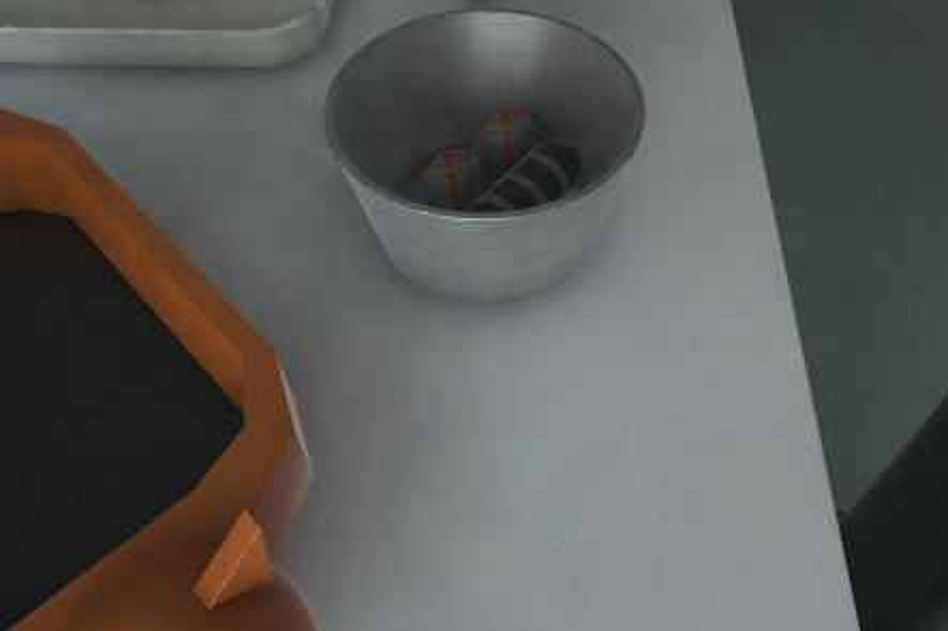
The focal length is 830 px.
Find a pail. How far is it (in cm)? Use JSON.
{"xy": [390, 108], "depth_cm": 32.8}
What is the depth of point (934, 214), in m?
1.358
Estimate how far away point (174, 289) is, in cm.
24.3
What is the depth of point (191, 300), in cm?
23.6
